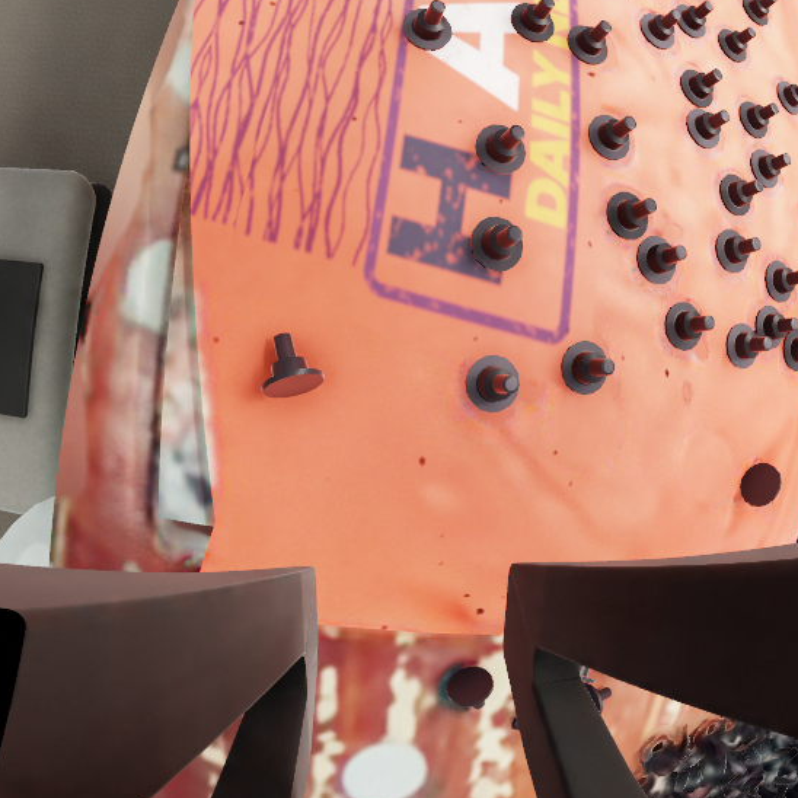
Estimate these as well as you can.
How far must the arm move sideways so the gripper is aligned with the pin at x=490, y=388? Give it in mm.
right: 23
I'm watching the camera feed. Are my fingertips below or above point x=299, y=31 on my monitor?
below
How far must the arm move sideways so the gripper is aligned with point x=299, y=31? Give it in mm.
left: 25
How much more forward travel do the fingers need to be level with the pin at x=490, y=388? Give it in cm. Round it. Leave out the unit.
6
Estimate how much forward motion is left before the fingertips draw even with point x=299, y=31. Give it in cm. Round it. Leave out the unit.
7
